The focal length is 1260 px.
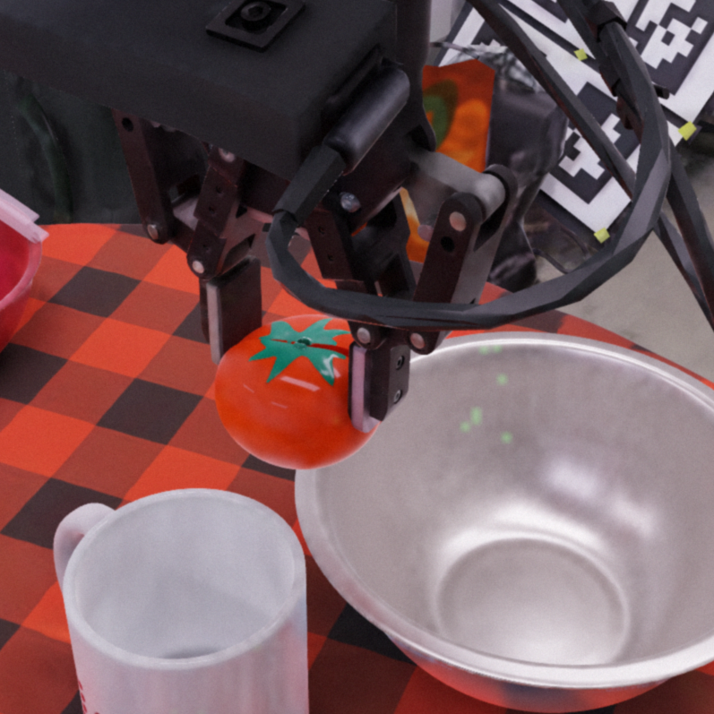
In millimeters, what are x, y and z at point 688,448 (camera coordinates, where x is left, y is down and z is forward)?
(-146, 40, 555)

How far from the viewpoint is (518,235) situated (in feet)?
6.37

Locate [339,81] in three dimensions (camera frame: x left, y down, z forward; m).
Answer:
(0.003, -0.054, 0.248)

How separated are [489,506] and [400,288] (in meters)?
0.21

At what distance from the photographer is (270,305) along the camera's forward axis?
73.1 cm

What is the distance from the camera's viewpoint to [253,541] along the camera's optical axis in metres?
0.47

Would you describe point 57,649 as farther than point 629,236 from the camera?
Yes

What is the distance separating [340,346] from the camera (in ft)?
1.41

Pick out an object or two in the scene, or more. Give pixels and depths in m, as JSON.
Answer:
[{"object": "silver metal bowl", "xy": [650, 500], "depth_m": 0.570}, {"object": "red tomato toy", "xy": [262, 392], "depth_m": 0.420}, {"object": "white mug", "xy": [176, 635], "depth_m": 0.514}]

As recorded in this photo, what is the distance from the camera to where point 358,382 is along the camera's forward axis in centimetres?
41.0

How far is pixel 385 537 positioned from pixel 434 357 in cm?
8.2

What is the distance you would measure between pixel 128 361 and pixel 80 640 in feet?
0.93

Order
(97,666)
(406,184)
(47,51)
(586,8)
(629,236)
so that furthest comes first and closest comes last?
1. (97,666)
2. (406,184)
3. (47,51)
4. (586,8)
5. (629,236)

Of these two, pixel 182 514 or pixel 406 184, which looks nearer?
pixel 406 184

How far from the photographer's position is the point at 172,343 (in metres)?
0.70

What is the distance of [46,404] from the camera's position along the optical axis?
66.1 centimetres

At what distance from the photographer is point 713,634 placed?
44.3cm
